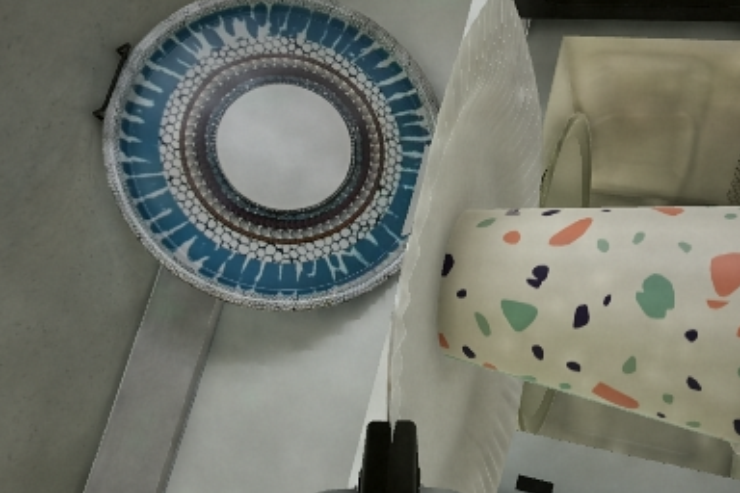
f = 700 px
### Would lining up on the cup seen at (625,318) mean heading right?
Yes

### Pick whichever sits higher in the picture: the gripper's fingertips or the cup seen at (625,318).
The cup seen at (625,318)

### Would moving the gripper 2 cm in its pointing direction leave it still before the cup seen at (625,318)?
Yes

